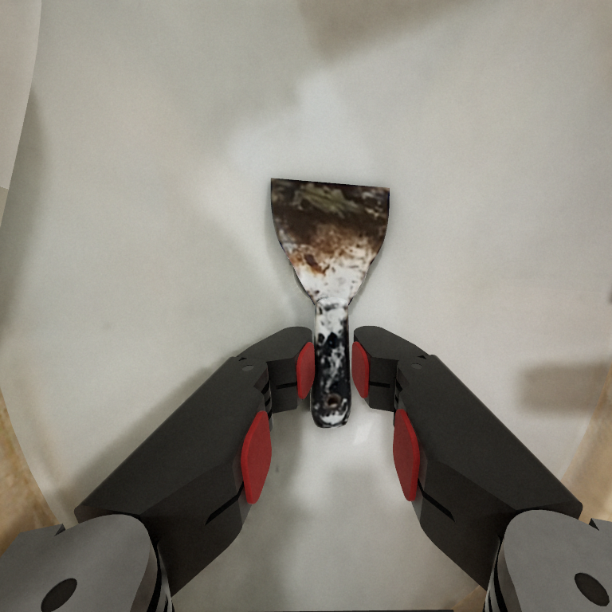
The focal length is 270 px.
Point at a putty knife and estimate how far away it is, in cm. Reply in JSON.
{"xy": [311, 221], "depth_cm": 21.6}
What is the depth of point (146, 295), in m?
0.169
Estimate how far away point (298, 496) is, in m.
0.201
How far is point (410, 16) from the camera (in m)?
0.177
